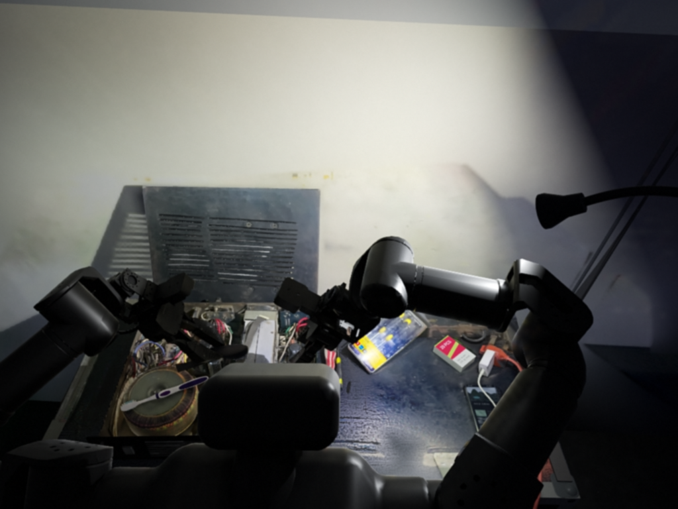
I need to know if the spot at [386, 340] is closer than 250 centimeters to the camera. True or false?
true
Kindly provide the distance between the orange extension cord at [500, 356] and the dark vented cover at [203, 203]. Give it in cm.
86
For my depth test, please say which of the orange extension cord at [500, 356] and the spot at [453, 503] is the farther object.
orange extension cord at [500, 356]
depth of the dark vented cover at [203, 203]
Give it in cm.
126
